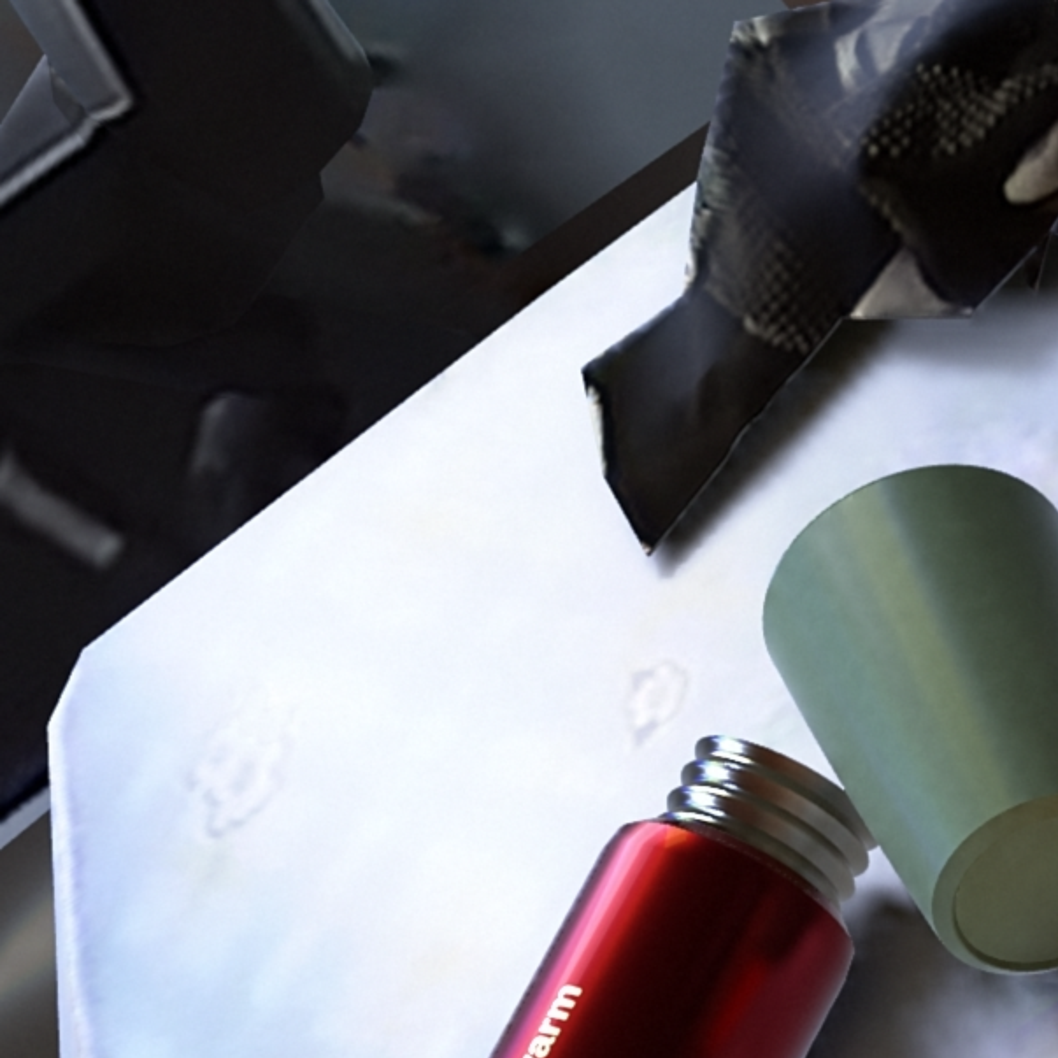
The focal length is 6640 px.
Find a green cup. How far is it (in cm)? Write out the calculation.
Location: (892, 637)
Edge pixels: (880, 477), (1045, 971)
Size in pixels = sqrt((1045 - 880)**2 + (971 - 477)**2) = 521 px
Physical size ~ 11.9 cm
Distance = focal length * physical size / size in pixels = 6640 * 11.9 / 521 = 151.7 cm
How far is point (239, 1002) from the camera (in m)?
1.648
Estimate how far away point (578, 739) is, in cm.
162.2
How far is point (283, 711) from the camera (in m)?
1.712
